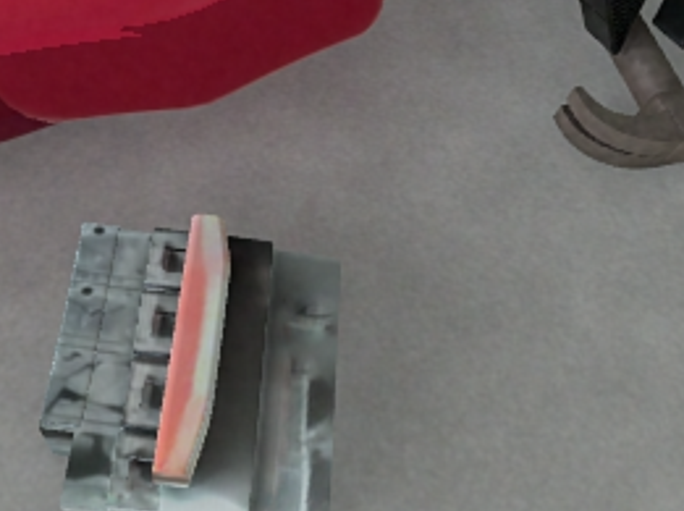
What's the straight distance from the surface at (289, 438) over to the grey blocky component at (187, 404)? Give it in millimetres. Number only.
50
Of the two, the grey blocky component at (187, 404) and the surface at (171, 1), which is closest to the camera?
grey blocky component at (187, 404)
Pick the nearer of the surface at (289, 438) and the surface at (632, 1).
surface at (289, 438)
Find the depth of the surface at (334, 347). Give it in millimetres. Number only.
280
Quick one: depth of the surface at (19, 100)? Give it in millimetres. Number only.
294
